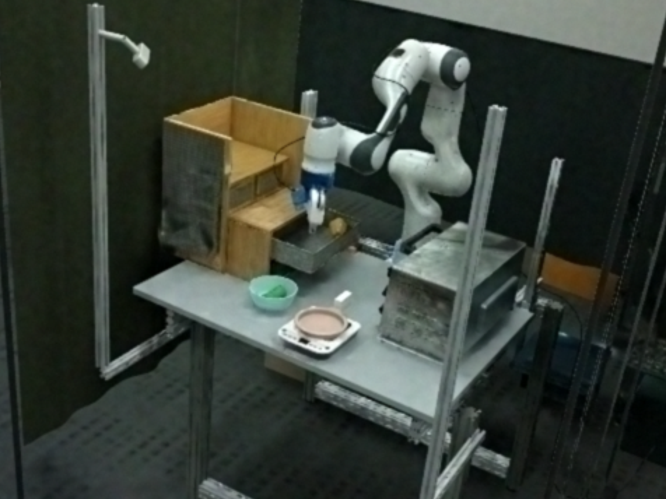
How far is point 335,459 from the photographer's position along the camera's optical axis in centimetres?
316.7

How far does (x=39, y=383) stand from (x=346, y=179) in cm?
166.2

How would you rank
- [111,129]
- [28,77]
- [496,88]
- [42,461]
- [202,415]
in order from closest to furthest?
[28,77] → [111,129] → [202,415] → [42,461] → [496,88]

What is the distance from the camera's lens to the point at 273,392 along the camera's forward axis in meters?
3.495

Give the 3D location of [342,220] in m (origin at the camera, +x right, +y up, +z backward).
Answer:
(0.026, 0.084, -2.571)

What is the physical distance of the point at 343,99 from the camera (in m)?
3.581

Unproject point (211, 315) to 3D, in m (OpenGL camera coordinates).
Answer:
(-0.310, -0.169, -2.307)

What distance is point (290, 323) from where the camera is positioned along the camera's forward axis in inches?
88.26

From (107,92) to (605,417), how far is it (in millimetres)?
2332

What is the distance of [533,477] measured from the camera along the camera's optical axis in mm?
3175

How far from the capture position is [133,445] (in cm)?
313.9

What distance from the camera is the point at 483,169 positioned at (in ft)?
5.252

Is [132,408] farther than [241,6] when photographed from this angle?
Yes

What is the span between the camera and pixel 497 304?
7.402 feet

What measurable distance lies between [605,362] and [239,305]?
163.2cm

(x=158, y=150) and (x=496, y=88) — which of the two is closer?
(x=158, y=150)

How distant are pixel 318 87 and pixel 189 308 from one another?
5.094 feet
